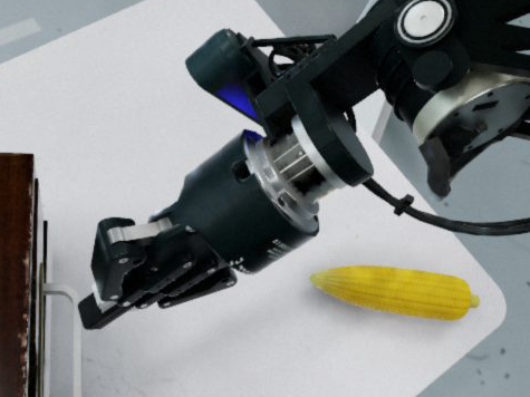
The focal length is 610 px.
How wide is the yellow corn from the gripper's point of view? Answer in mm. -> 49 mm
Give me the longest visible dimension of the yellow corn. Answer in mm. -> 197 mm
